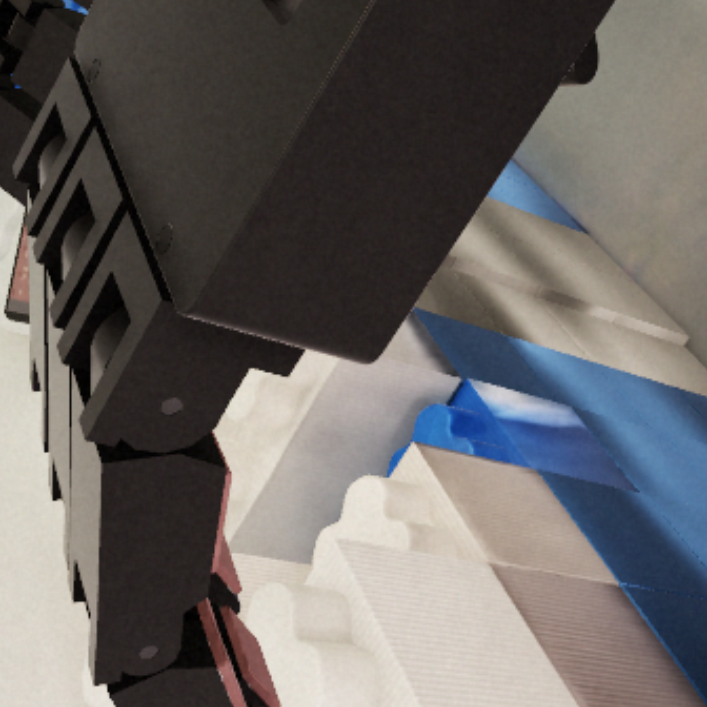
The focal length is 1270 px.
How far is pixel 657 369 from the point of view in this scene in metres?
1.718

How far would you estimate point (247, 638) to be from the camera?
0.349 metres

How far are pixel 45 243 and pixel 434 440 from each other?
1.026 metres

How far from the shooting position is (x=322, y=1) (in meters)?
0.188

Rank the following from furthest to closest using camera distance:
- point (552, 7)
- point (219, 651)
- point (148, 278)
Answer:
point (219, 651) → point (148, 278) → point (552, 7)

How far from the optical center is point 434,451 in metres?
1.125

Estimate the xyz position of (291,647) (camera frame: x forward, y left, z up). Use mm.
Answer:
(850, 41, -191)

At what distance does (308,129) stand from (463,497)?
912mm

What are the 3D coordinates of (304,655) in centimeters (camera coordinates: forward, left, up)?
(83.7, 3.2, -19.4)

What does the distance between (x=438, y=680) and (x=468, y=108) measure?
69.6 cm

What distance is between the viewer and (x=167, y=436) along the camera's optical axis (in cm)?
22.3

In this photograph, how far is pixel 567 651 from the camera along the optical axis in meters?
0.960

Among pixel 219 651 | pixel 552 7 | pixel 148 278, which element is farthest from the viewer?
pixel 219 651

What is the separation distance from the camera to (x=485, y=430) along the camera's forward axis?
1277mm

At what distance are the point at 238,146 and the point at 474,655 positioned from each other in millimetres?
736

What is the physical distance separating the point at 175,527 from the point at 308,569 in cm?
93.6

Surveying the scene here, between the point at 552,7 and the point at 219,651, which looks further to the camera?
the point at 219,651

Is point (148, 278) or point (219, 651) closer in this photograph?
point (148, 278)

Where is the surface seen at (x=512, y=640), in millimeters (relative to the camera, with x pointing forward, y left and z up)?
(930, -114, -205)

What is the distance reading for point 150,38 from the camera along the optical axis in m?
0.241

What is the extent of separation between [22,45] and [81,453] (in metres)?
0.222

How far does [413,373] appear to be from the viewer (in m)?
1.291
